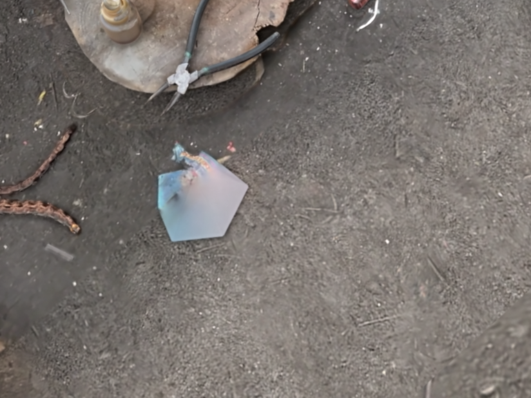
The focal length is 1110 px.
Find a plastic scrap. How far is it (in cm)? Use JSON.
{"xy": [191, 200], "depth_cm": 124.4}
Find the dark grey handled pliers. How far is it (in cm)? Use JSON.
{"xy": [183, 83], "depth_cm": 122.0}
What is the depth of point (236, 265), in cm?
123.6
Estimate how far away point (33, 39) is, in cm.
130.2
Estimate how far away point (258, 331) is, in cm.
122.7
